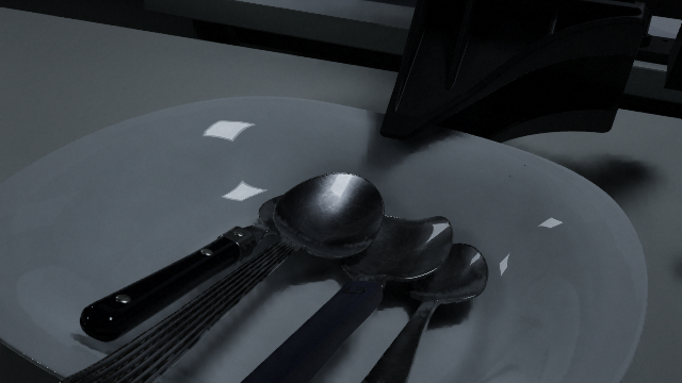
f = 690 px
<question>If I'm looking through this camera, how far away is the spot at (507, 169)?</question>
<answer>29.7 centimeters</answer>
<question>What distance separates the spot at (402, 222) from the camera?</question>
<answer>29.2 centimeters</answer>
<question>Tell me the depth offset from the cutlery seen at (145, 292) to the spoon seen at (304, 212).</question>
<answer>9.1 centimeters</answer>
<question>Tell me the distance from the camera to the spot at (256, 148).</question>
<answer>31.8 centimeters</answer>
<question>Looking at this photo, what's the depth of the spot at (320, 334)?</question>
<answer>17.6 centimeters</answer>
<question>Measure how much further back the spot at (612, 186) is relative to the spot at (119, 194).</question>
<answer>10.7 centimeters</answer>
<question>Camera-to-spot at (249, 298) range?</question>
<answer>24.6 centimeters</answer>
